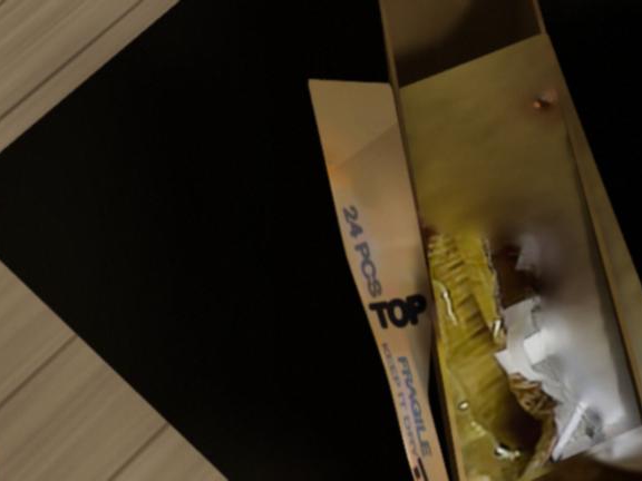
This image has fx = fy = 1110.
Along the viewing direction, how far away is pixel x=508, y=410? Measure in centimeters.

75.4

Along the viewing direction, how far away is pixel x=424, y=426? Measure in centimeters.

73.4

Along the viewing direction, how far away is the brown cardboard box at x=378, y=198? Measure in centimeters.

82.2

